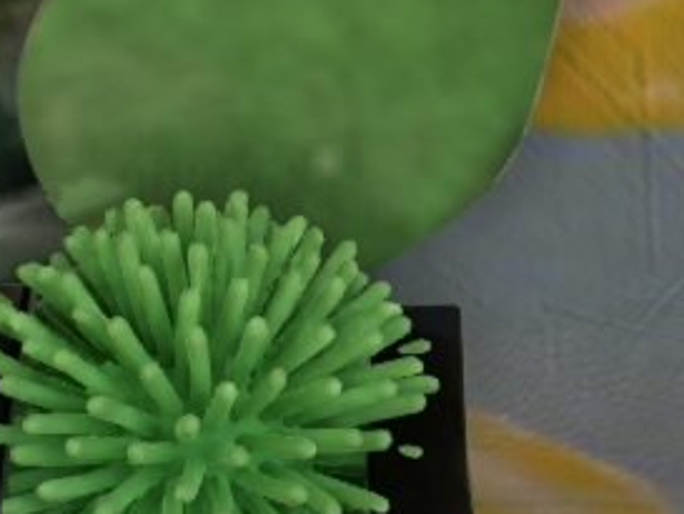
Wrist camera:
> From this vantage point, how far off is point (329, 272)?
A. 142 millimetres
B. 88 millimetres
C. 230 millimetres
A
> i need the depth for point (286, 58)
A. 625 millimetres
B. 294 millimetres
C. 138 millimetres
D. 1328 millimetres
C
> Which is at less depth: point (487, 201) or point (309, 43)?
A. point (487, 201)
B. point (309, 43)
B
